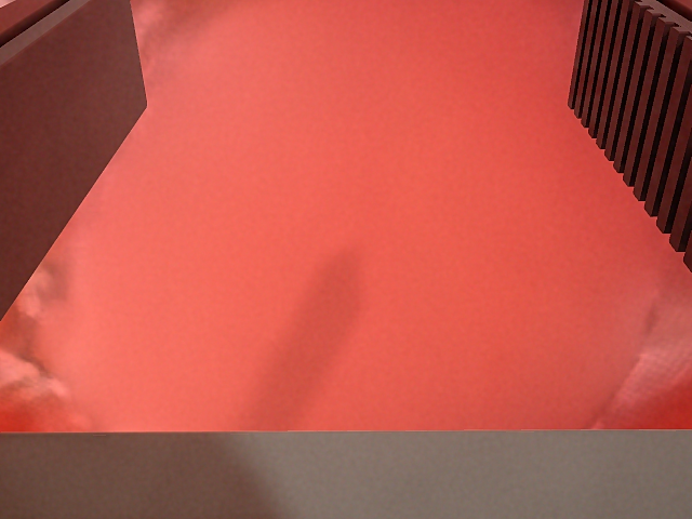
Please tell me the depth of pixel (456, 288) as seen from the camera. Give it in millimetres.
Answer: Maybe 202 millimetres.
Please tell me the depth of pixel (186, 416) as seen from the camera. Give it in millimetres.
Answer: Maybe 224 millimetres.
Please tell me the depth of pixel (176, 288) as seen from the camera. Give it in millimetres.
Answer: Maybe 203 millimetres.
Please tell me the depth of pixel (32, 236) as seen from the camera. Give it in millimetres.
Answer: Maybe 77 millimetres.
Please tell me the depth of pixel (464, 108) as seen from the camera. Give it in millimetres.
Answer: Maybe 178 millimetres.
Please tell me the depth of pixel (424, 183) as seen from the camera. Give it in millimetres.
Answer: Maybe 188 millimetres.
